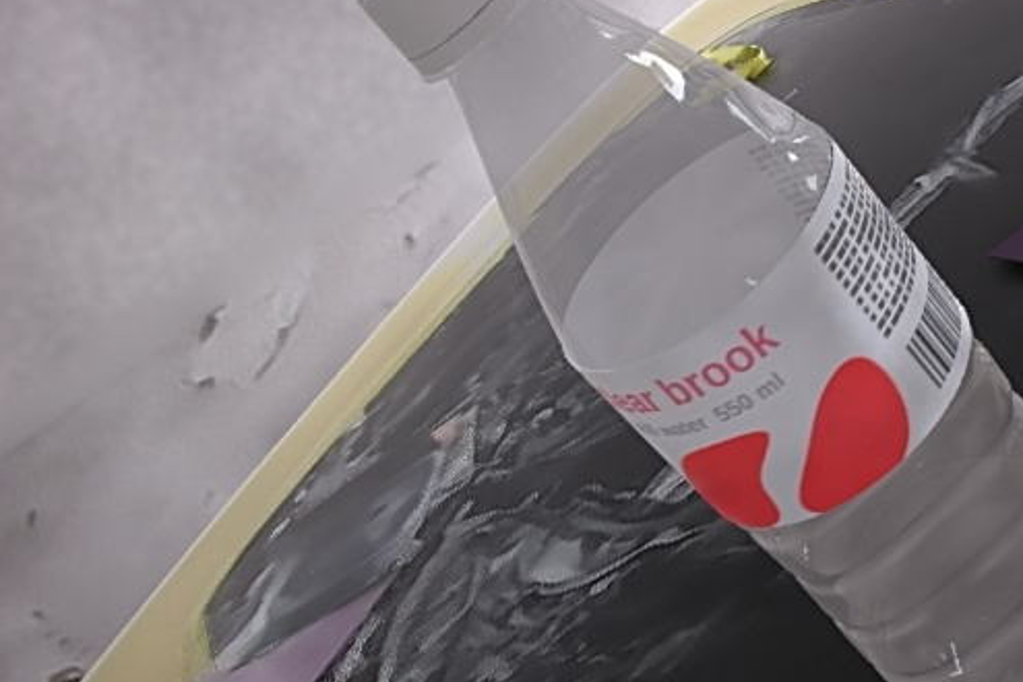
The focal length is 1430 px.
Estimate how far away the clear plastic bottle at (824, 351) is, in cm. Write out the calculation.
True size ≈ 6.2 cm
Endpoints: (689, 483), (923, 256)
Apparent size = √((923 − 689)² + (483 − 256)²) = 326 px
Depth = focal length × true size ÷ apparent size = 1430 × 6.2 ÷ 326 = 27.2 cm
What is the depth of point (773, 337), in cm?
25.2
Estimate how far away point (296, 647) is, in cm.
68.6
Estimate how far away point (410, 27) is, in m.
0.24
